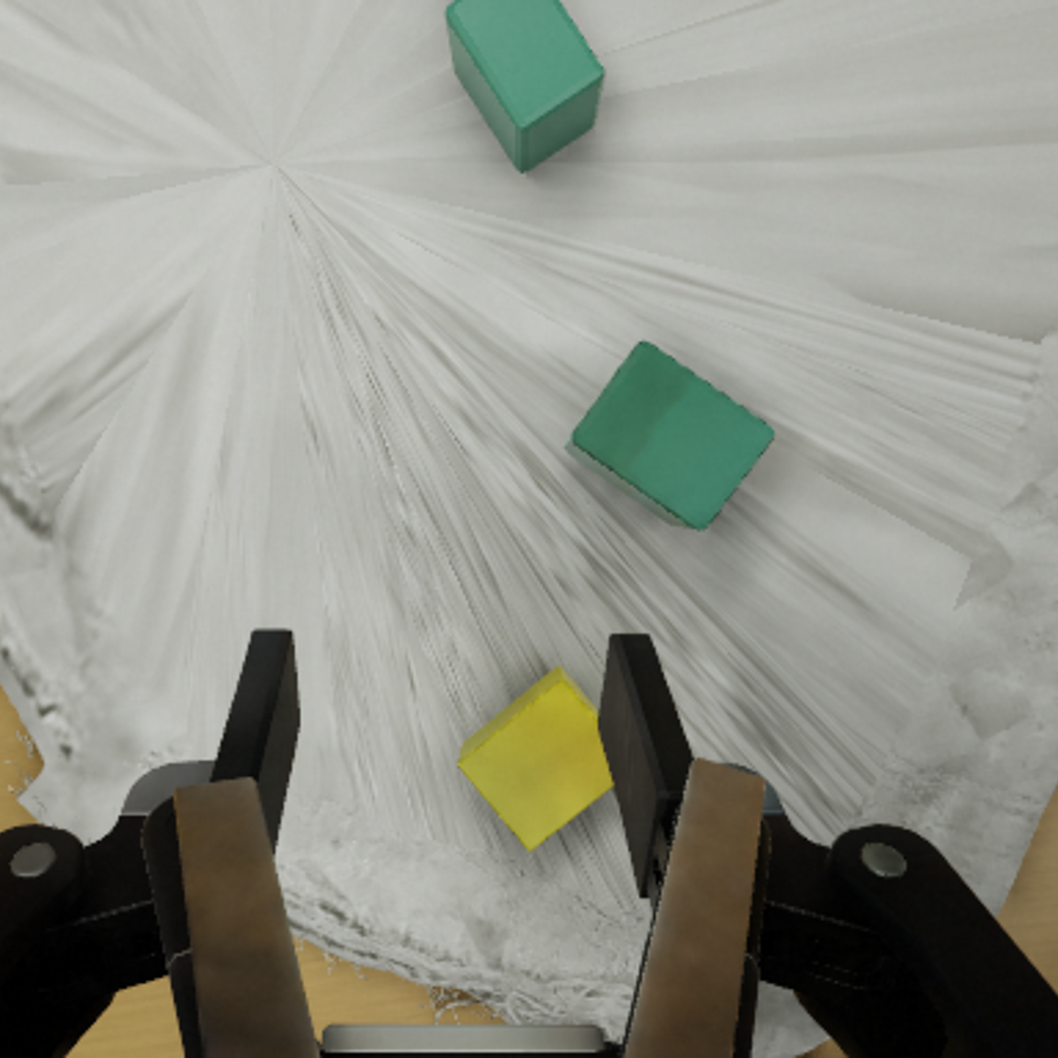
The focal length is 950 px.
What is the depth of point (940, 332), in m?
0.248
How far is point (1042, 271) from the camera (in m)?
0.244
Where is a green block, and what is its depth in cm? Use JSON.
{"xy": [659, 422], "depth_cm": 21.5}
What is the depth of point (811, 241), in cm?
25.0
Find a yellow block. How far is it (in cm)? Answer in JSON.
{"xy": [552, 756], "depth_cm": 24.1}
